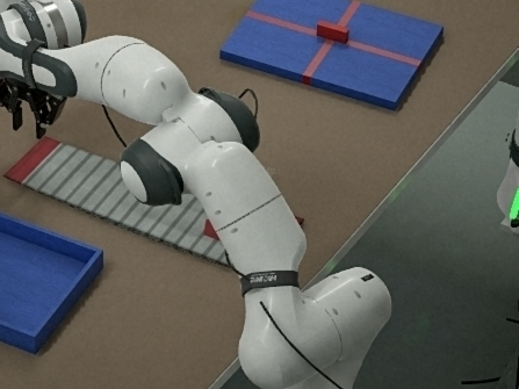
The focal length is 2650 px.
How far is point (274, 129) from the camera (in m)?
4.51
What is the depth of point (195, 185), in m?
3.83
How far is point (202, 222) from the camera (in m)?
4.32
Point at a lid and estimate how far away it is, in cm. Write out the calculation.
Pixel: (292, 42)
Opposite edges: (243, 16), (421, 69)
Apparent size = sqrt((421 - 243)^2 + (69 - 16)^2) = 186 px
Physical size: about 33.7 cm
Depth = focal length * physical size / apparent size = 2650 * 33.7 / 186 = 480.1 cm
